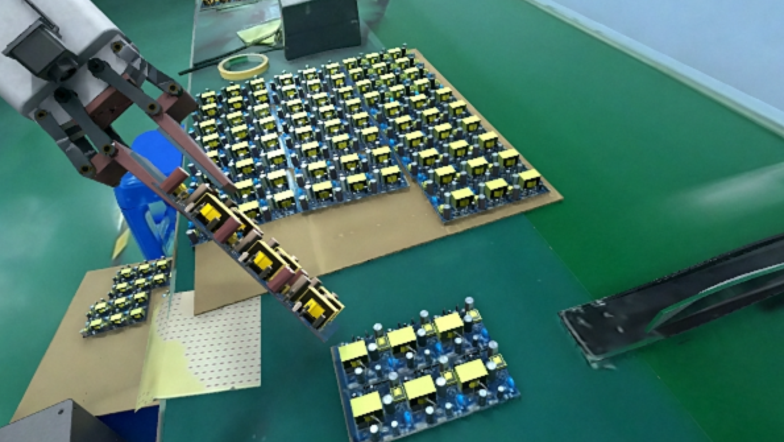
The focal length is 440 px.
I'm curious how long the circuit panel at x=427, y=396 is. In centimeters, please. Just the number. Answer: 13.4
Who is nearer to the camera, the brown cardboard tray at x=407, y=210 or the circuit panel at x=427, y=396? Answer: circuit panel
